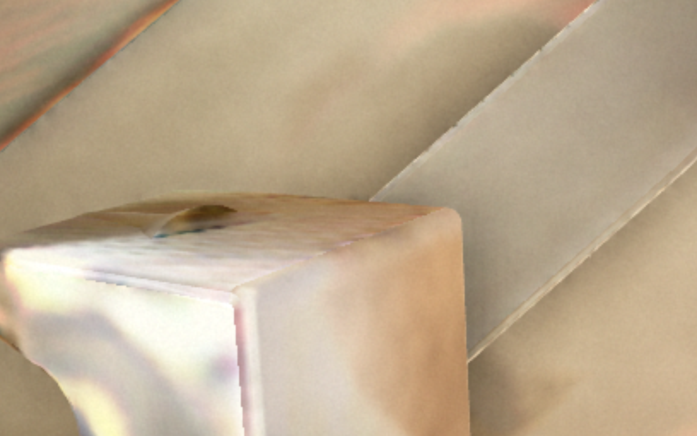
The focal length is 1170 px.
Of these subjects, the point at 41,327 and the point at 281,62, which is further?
the point at 281,62

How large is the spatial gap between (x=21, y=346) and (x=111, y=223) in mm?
13

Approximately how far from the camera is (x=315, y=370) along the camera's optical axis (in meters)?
0.081

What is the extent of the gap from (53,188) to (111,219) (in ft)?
0.164

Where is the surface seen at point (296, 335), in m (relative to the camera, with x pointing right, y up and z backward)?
(-0.004, -0.008, -0.079)

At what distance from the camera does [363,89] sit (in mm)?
144

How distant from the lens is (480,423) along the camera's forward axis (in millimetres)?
139

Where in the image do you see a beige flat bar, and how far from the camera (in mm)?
[576, 106], 114 mm

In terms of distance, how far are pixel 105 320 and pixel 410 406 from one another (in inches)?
0.97

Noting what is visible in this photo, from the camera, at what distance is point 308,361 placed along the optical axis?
0.264ft

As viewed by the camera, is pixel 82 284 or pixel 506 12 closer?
pixel 82 284

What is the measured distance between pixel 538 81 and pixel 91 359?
0.174 ft

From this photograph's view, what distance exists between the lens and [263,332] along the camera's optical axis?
0.251 feet

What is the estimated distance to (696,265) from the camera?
0.138 metres

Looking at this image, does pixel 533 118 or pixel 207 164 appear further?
pixel 207 164

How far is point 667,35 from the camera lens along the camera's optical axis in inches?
4.48

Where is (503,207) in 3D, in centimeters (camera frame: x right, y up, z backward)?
(1.5, 0.1, -11.4)

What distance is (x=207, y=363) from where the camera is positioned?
78 millimetres
